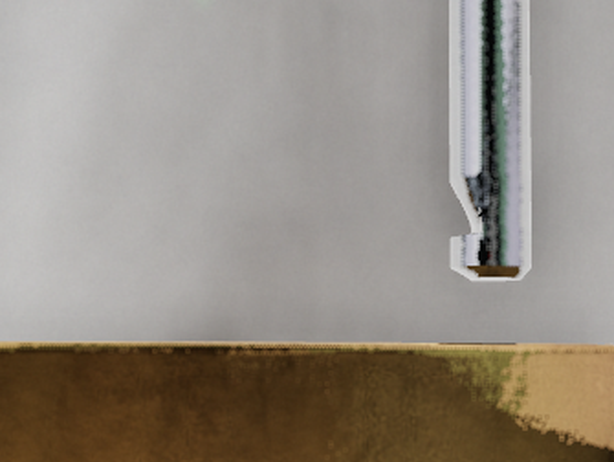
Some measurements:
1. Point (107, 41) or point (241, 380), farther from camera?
Point (107, 41)
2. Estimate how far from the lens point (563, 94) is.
13.7 cm
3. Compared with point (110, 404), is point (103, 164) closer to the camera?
Nope
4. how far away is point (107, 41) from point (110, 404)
6.2 cm
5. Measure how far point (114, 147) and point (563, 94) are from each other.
4.5 cm
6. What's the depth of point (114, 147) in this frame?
13.8 cm
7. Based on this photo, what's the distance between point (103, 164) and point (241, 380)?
5.7 cm
